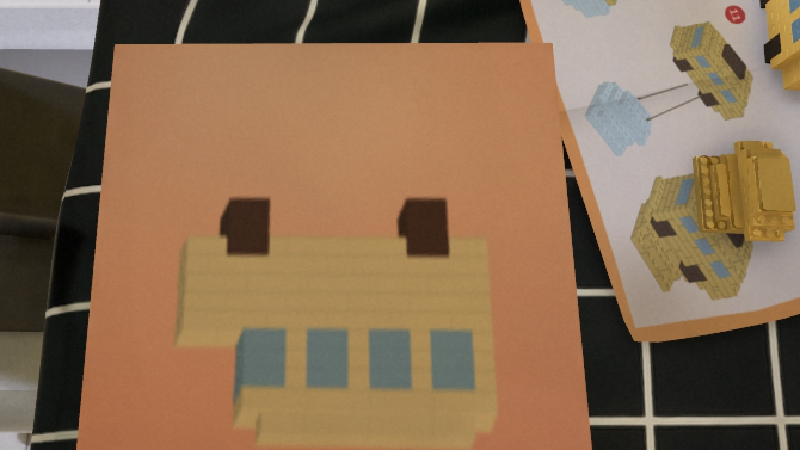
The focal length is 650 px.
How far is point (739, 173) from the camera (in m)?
0.227
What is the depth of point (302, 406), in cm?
9.9
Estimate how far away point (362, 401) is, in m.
0.099
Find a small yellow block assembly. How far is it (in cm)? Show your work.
Location: (726, 190)
Endpoints: (715, 156), (722, 232)
Size in the image = sqrt((722 - 715)^2 + (232 - 156)^2) = 76 px
Actual size: about 2.7 cm
Depth = focal length * actual size / size in the image = 650 * 2.7 / 76 = 23.1 cm
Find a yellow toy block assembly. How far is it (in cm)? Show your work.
Location: (763, 197)
Endpoints: (760, 140), (772, 242)
Size in the image = sqrt((772 - 760)^2 + (242 - 140)^2) = 103 px
Actual size: about 3.5 cm
Depth = focal length * actual size / size in the image = 650 * 3.5 / 103 = 22.1 cm
